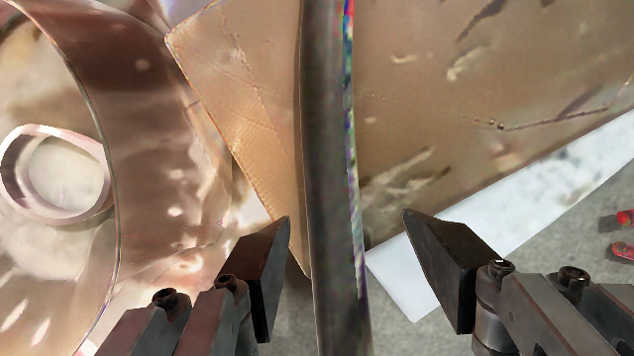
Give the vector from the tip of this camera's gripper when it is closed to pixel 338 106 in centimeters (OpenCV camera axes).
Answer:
(-0.3, -5.2, 0.6)

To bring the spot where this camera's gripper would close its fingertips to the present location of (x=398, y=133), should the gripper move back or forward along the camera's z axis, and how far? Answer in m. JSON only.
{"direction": "forward", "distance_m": 0.033}

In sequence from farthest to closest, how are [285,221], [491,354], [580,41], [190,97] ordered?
[190,97] > [580,41] > [285,221] > [491,354]

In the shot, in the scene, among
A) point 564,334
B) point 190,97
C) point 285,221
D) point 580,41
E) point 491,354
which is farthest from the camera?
point 190,97

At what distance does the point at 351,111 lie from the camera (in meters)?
0.149

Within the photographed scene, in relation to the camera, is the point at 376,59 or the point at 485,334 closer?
the point at 485,334

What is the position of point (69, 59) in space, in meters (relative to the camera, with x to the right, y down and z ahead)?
(-0.163, -0.078, 0.199)

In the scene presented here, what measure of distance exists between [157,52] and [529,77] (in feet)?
0.861

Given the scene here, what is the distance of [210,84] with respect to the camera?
0.172 meters

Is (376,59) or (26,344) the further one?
(26,344)

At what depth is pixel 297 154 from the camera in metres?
0.175

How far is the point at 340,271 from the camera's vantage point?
15.2 centimetres

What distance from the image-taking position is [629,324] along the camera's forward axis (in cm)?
4.7

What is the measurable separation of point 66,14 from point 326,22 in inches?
7.93

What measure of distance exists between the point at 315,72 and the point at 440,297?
10.6cm

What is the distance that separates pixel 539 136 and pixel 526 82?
3.1cm

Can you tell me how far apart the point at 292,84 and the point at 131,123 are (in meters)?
0.127

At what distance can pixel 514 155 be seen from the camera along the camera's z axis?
16.9 centimetres

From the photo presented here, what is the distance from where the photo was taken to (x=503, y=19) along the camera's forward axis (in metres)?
0.159

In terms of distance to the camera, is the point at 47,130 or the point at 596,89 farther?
the point at 47,130

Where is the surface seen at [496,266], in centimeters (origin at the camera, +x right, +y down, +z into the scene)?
(4.1, 2.0, 6.8)

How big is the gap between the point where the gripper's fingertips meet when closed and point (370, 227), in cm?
4.7

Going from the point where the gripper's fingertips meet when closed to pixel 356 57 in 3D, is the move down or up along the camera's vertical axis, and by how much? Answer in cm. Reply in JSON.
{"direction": "up", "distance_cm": 8.4}

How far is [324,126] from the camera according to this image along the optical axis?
0.144 m

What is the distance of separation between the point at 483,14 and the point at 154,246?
26.4cm

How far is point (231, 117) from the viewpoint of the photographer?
6.86 inches

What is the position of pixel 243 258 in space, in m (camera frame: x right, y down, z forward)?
(-0.022, 0.024, 0.089)
